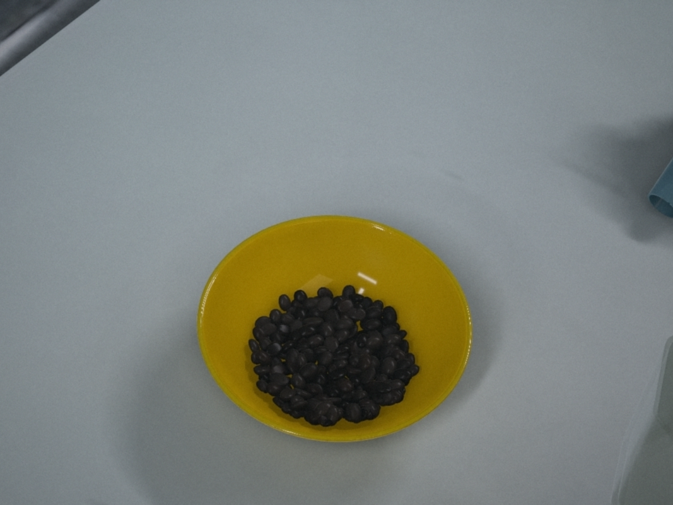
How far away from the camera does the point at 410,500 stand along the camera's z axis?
2.236 ft

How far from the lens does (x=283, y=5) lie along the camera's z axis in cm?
92.8

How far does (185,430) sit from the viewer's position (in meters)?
0.701

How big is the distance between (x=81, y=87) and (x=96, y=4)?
0.086 meters

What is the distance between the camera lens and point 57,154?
32.43 inches

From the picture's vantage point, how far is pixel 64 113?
847mm

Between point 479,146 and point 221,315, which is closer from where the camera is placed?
point 221,315

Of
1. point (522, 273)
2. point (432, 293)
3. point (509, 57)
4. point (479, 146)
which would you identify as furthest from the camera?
point (509, 57)

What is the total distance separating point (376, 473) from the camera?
27.19 inches

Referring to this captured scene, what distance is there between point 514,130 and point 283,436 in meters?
0.288

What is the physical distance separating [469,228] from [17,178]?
29.1 cm

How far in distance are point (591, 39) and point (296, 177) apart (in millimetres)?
260

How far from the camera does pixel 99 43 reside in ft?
2.926

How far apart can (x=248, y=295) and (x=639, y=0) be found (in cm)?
42.1

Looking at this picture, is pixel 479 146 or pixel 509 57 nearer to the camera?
pixel 479 146

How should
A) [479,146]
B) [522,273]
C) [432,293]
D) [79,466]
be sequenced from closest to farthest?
[79,466], [432,293], [522,273], [479,146]

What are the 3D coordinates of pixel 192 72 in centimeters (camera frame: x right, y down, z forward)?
(-10.0, -12.6, 87.9)

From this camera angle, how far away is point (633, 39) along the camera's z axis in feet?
3.044

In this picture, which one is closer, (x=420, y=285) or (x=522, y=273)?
(x=420, y=285)

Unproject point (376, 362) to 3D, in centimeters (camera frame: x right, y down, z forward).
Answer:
(2.3, 6.3, 71.7)

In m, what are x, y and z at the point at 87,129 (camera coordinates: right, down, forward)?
(-0.166, -0.082, 0.840)

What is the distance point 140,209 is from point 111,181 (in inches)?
1.21

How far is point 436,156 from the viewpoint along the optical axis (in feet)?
2.763
